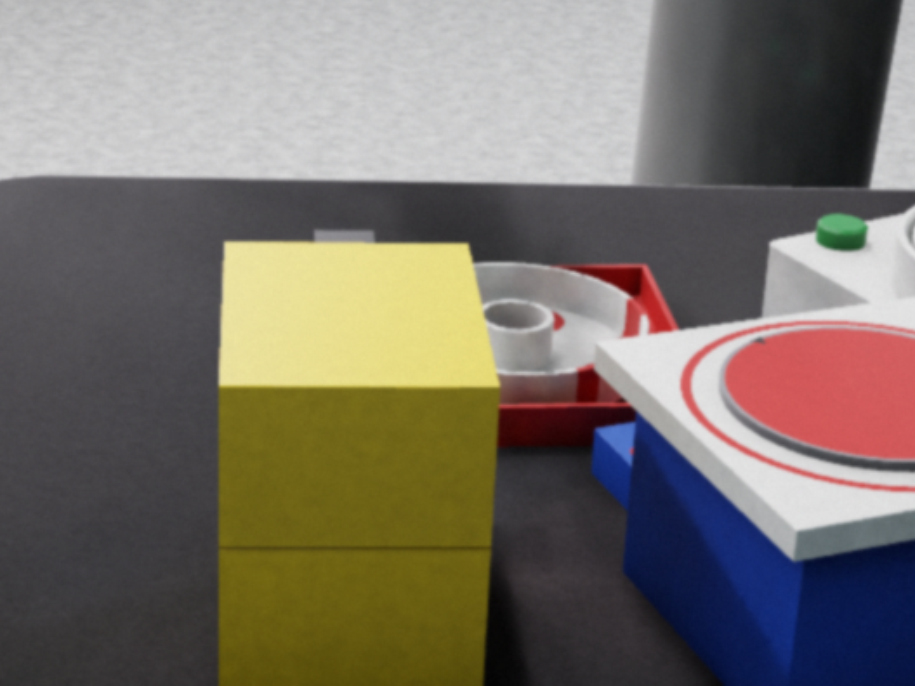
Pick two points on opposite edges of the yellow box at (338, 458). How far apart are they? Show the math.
Physical span ≈ 9.6 cm
Opposite edges: (219, 458), (496, 458)
Span in the image = 496 - 219 = 277 px
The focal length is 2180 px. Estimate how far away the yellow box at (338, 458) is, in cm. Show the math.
Depth = focal length × physical span / span in the image = 2180 × 9.6 / 277 = 75.6 cm
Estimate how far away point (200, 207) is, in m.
1.217
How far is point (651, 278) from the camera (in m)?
1.092
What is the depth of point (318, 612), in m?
0.776
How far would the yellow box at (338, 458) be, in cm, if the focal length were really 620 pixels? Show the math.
Depth = focal length × physical span / span in the image = 620 × 9.6 / 277 = 21.5 cm
